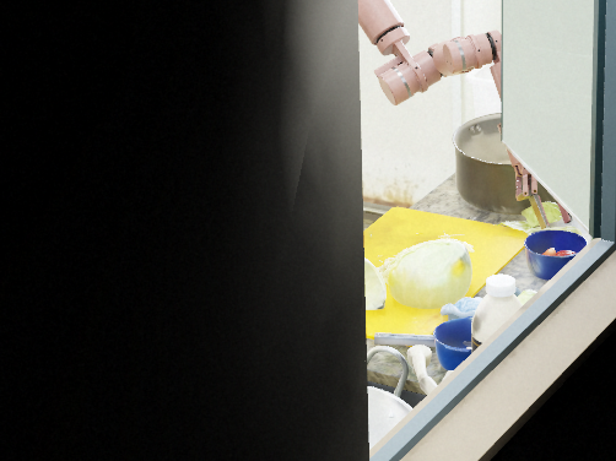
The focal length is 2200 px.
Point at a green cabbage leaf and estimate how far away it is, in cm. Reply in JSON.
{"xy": [528, 213], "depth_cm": 400.5}
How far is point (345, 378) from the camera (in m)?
2.505
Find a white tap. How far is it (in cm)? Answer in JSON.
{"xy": [420, 358], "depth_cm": 328.7}
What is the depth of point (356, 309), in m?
2.498
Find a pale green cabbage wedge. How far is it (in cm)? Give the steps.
Pixel: (421, 269)
Edge pixels: (387, 275), (472, 275)
Size in pixels = 472 - 387 = 85 px
Actual size: about 14.5 cm
Depth = focal length * actual size / size in pixels = 2200 * 14.5 / 85 = 375.3 cm
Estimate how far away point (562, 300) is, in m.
3.258
